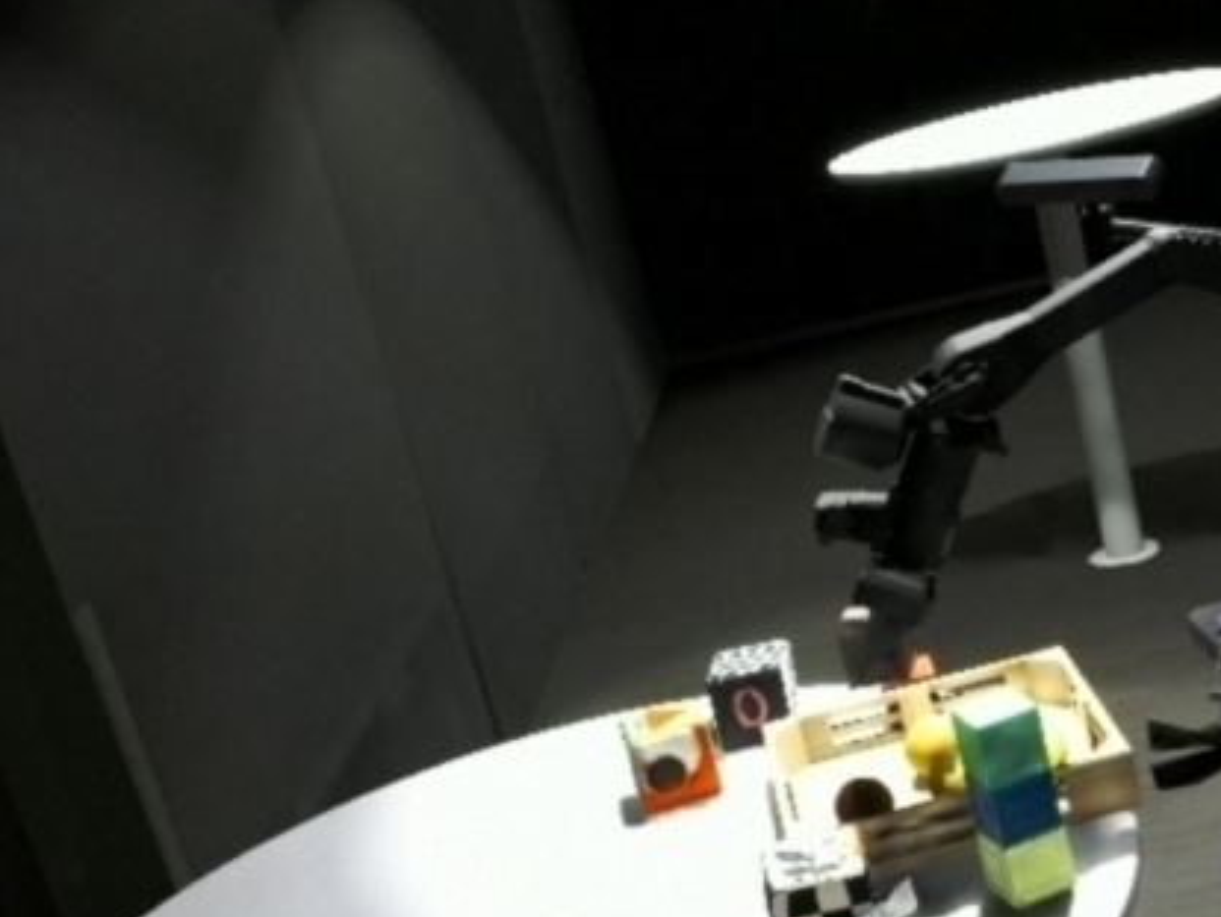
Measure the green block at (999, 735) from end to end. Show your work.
Real span: about 7.0 cm
Edges: (986, 696), (1014, 780)
Span in the image = sqrt((1014 - 986)^2 + (780 - 696)^2) = 89 px
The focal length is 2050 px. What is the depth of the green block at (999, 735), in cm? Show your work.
Depth = focal length * real span / span in the image = 2050 * 7.0 / 89 = 161.2 cm
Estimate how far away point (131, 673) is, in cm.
246.0
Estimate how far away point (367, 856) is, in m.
1.99
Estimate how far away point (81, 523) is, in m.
2.42
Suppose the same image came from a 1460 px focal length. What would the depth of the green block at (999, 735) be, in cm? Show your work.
Depth = focal length * real span / span in the image = 1460 * 7.0 / 89 = 114.8 cm
